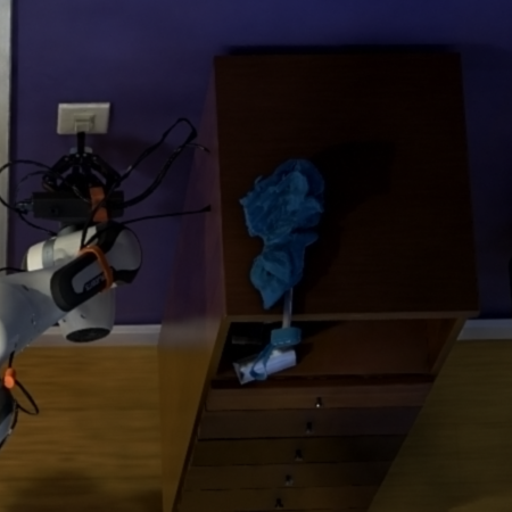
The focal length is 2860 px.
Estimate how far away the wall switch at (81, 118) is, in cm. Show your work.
Real size ≈ 8.0 cm
Edge pixels: (58, 119), (109, 117)
Apparent size = √((109 − 58)² + (119 − 117)²) = 51 px
Distance from the camera = focal length × real size / apparent size = 2860 × 8.0 / 51 = 448.6 cm
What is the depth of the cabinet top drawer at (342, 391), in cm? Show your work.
Real size ≈ 35.2 cm
Edge pixels: (208, 395), (431, 390)
Apparent size = √((431 − 208)² + (395 − 390)²) = 223 px
Distance from the camera = focal length × real size / apparent size = 2860 × 35.2 / 223 = 451.4 cm
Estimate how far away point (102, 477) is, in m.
5.52
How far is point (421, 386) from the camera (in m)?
4.49
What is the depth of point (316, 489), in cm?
510.8
